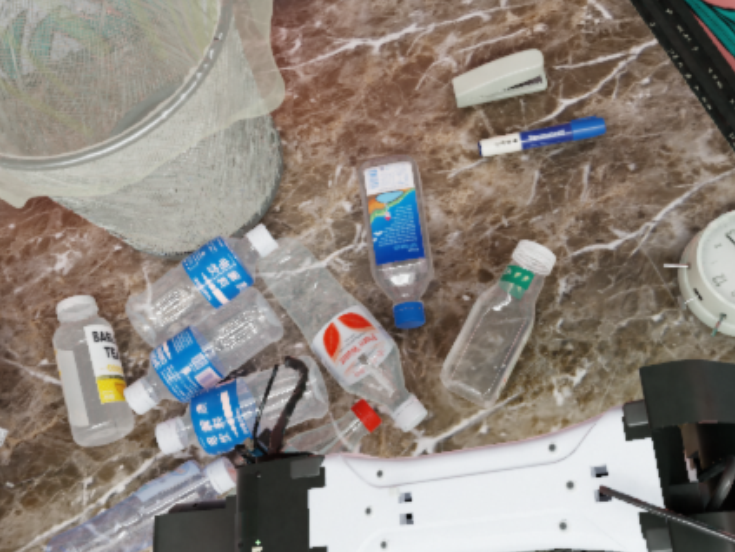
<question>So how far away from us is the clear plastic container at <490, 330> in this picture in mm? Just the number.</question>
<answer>775</answer>
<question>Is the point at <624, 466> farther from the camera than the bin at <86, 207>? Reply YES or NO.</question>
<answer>NO.</answer>
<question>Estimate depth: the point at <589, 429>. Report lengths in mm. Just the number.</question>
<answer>363</answer>
